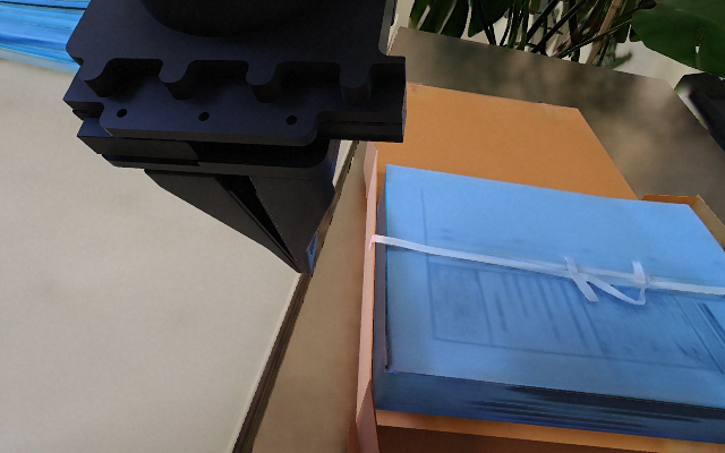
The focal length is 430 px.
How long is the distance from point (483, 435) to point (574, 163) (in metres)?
0.375

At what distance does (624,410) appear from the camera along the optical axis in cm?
25.8

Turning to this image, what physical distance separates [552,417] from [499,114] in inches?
16.71

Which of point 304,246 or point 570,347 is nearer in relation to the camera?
point 304,246

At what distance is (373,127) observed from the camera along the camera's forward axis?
9.3 cm

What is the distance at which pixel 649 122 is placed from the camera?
0.639 m

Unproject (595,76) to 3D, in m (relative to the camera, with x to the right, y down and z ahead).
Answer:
(0.405, -0.261, 0.746)

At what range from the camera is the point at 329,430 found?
260 millimetres

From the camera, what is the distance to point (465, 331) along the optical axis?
26.2 centimetres

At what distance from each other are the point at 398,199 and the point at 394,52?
0.445m

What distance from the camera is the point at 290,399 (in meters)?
0.271

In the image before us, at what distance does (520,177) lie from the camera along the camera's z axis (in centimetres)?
48.4

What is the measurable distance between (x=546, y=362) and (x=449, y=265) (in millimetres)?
86

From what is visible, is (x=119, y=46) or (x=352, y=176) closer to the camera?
(x=119, y=46)

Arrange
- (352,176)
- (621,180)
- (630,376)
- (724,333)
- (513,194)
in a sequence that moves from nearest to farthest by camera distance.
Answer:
1. (630,376)
2. (724,333)
3. (513,194)
4. (352,176)
5. (621,180)

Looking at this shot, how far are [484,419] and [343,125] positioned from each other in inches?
9.72

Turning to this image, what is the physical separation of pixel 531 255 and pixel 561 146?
28.8 cm

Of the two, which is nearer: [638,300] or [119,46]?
[119,46]

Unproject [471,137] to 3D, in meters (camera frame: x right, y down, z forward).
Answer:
(0.136, -0.111, 0.533)

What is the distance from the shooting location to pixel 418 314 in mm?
266

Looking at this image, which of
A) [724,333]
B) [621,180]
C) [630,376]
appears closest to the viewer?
[630,376]

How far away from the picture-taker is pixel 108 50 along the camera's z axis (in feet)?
0.321

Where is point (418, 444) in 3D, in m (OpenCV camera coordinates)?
(0.034, 0.131, 0.258)
